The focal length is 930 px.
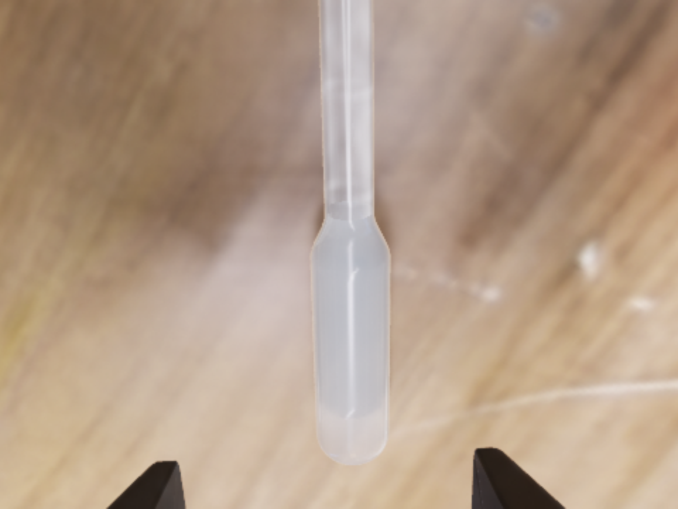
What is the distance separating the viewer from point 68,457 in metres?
0.163

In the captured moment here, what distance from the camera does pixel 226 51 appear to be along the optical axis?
0.427 feet

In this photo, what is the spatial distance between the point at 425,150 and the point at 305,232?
0.022 metres

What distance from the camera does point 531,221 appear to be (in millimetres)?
143

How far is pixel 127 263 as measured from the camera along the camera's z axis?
145 millimetres

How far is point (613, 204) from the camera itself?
142mm

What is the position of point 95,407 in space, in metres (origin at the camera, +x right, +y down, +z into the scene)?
(-0.042, 0.026, 0.158)

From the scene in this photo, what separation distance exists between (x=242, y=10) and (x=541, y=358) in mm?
74

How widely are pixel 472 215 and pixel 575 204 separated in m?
0.016

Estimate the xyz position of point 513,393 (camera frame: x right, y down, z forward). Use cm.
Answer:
(3.0, 2.4, 15.8)

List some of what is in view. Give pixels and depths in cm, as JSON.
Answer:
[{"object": "clear plastic pipette", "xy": [341, 386], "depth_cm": 14.2}]

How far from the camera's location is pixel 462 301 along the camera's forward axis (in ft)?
0.491

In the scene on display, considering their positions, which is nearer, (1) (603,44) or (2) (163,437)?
(1) (603,44)

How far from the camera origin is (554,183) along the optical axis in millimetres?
141

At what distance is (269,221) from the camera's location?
0.467 ft

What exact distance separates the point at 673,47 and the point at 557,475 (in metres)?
0.077
